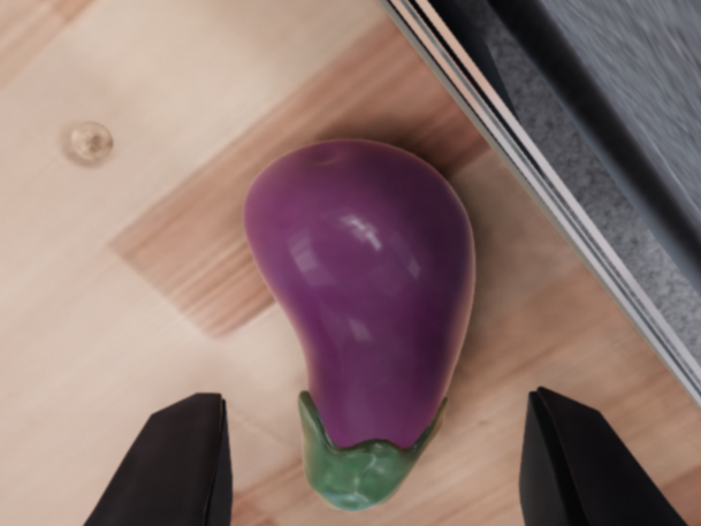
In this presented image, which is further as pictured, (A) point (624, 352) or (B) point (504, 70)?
(B) point (504, 70)

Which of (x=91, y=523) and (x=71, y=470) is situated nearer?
(x=91, y=523)

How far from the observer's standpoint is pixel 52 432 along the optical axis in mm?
177

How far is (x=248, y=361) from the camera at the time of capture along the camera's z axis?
0.170 meters

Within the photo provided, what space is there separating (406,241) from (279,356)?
0.051m

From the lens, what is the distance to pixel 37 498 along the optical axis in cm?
18.7

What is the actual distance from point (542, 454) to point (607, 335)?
0.150 ft

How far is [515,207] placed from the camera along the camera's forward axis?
15.5 cm

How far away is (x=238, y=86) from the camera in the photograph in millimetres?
142

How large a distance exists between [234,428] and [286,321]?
1.16 inches

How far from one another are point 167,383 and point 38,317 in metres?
0.029

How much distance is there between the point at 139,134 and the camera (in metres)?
0.146

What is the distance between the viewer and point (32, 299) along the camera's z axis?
0.161 meters

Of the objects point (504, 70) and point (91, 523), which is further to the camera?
point (504, 70)

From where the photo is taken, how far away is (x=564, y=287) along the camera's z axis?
0.164m

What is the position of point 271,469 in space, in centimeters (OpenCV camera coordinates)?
(-1.7, 4.5, 18.4)

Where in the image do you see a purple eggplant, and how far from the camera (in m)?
[373,368], 0.143 m

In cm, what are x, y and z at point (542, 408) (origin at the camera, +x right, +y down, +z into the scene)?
(3.2, 2.4, 13.8)
